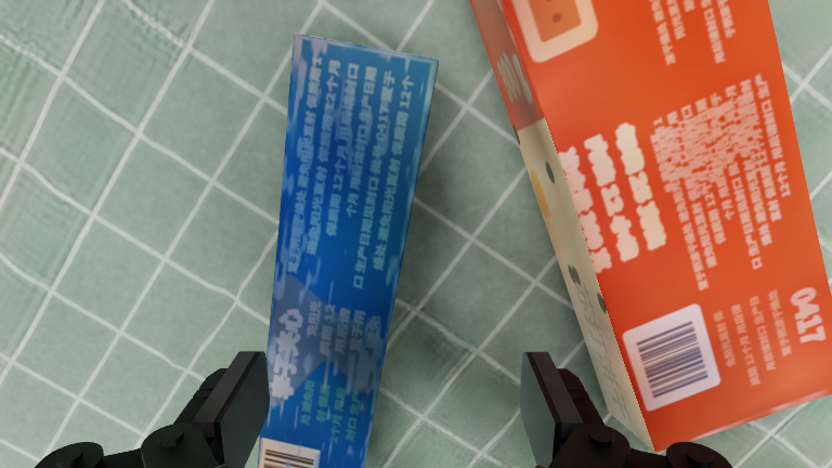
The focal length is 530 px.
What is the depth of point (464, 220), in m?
0.247
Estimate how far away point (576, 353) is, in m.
0.264
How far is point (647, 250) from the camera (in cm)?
20.5
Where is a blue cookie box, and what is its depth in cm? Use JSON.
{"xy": [330, 277], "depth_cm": 20.1}
